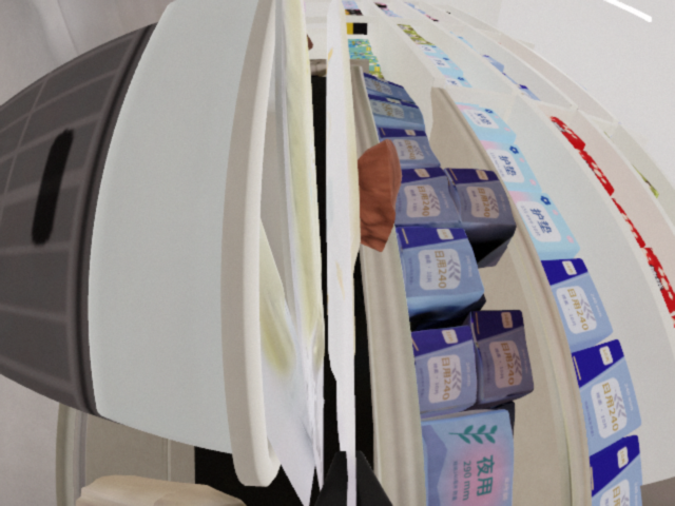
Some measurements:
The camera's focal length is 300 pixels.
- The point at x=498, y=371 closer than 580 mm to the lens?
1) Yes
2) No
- 1)
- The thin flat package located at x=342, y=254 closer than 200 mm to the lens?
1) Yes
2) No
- 1)
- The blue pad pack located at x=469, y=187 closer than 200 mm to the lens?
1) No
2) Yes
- 1)
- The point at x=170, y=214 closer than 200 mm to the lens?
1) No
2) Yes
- 2)
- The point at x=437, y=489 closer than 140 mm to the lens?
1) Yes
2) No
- 2)
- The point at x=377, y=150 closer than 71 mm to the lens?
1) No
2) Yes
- 1)
